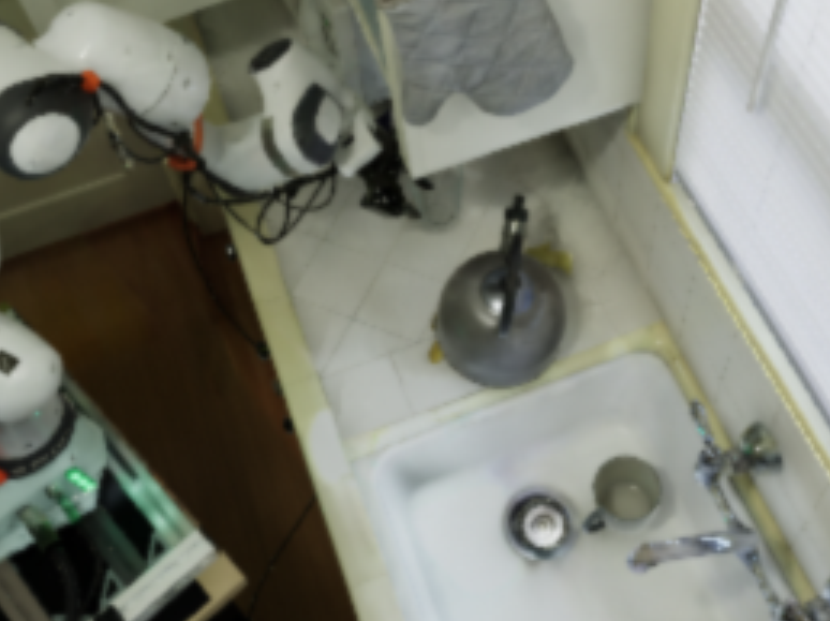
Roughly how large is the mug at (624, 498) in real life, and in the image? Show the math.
Physical size ≈ 11.2 cm
Edge pixels: (616, 530), (635, 457)
Apparent size = √((635 − 616)² + (530 − 457)²) = 75 px
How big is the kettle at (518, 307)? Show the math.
Physical size ≈ 20.0 cm
Edge pixels: (444, 357), (559, 280)
Apparent size = √((559 − 444)² + (357 − 280)²) = 138 px
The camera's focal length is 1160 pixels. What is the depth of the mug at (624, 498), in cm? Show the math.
Distance from the camera = focal length × physical size ÷ apparent size = 1160 × 11.2 ÷ 75 = 173.2 cm
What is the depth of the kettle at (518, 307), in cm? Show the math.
Distance from the camera = focal length × physical size ÷ apparent size = 1160 × 20.0 ÷ 138 = 168.1 cm
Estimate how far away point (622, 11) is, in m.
1.377
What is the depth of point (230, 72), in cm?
204.1
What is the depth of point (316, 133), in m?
1.446
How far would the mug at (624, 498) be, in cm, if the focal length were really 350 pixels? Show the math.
Distance from the camera = focal length × physical size ÷ apparent size = 350 × 11.2 ÷ 75 = 52.3 cm
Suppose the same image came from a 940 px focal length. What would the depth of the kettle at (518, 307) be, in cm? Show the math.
Distance from the camera = focal length × physical size ÷ apparent size = 940 × 20.0 ÷ 138 = 136.2 cm
